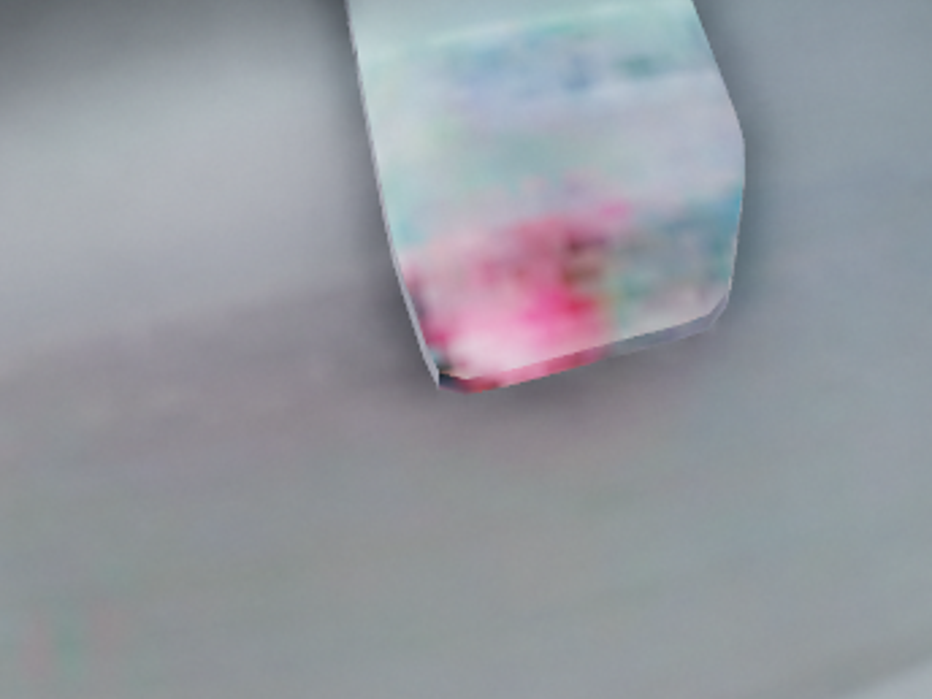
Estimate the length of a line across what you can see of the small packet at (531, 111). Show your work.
Physical span ≈ 3.8 cm
Endpoints: (371, 149), (717, 68)
Span in the image = √((717 − 371)² + (149 − 68)²) = 355 px
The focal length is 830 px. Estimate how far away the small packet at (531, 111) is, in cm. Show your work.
Distance = focal length × physical span ÷ span in the image = 830 × 3.8 ÷ 355 = 8.9 cm
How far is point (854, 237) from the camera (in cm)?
9.0
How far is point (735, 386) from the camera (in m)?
0.08
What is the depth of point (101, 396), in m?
0.08
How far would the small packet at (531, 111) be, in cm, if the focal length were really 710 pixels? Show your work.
Distance = focal length × physical span ÷ span in the image = 710 × 3.8 ÷ 355 = 7.6 cm
